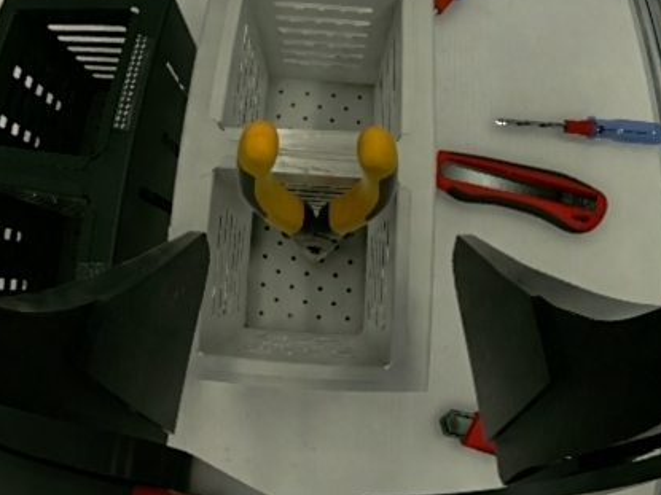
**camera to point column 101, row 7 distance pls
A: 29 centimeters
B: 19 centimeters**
B

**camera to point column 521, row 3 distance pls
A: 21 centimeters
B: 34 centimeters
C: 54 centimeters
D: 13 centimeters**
B

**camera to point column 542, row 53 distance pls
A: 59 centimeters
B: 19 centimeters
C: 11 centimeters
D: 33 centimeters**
D

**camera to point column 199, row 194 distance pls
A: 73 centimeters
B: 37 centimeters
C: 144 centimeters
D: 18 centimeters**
D

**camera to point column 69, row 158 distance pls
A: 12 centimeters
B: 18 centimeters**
B

